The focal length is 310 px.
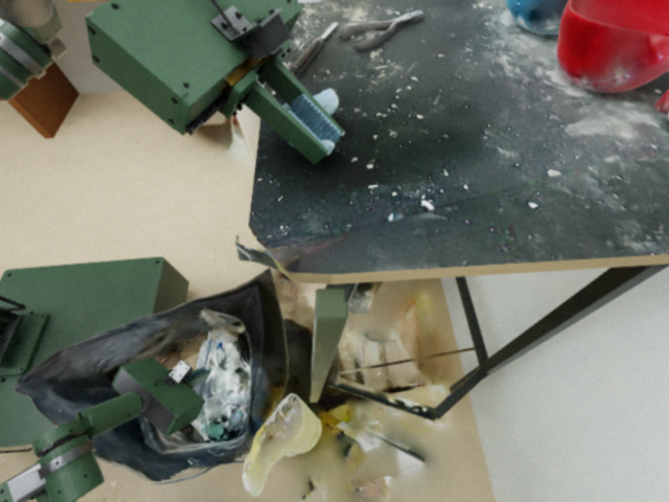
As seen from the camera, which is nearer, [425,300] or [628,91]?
[628,91]

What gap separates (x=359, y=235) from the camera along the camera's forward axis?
263 mm

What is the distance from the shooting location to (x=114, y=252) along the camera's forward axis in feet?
4.43

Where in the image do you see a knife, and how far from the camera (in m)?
(302, 62), 0.380 m

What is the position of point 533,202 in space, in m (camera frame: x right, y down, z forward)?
(0.180, -0.044, 0.276)

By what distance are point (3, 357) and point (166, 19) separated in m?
1.08

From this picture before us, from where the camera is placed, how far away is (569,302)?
1.506ft

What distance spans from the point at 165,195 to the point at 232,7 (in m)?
1.47

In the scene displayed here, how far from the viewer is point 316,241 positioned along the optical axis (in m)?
0.26

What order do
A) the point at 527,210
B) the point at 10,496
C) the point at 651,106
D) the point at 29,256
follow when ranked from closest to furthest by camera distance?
the point at 527,210
the point at 651,106
the point at 10,496
the point at 29,256

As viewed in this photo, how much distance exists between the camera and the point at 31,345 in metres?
0.89

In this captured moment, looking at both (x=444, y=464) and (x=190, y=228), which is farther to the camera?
(x=190, y=228)

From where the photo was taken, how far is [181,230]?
140.0cm

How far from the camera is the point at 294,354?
3.662 feet

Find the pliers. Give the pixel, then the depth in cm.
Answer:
(392, 26), 41.9 cm

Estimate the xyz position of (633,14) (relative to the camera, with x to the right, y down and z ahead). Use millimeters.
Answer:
(344, -272, 348)

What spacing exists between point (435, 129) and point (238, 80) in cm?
20.2

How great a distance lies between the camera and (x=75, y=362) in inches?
23.85

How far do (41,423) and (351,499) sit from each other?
85.1 cm
